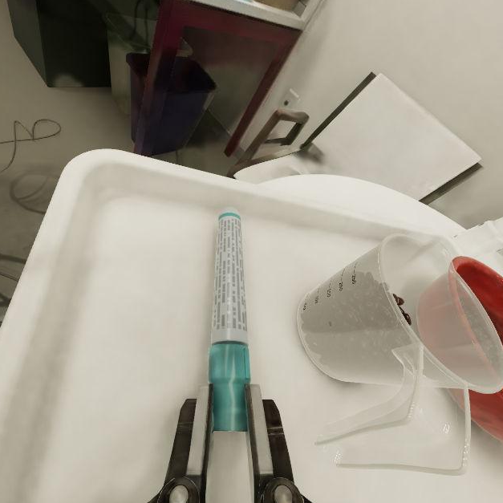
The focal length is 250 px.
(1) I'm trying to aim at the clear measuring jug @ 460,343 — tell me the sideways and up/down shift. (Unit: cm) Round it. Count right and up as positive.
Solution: +14, +0
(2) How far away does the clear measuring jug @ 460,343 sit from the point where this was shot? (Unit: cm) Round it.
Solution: 15
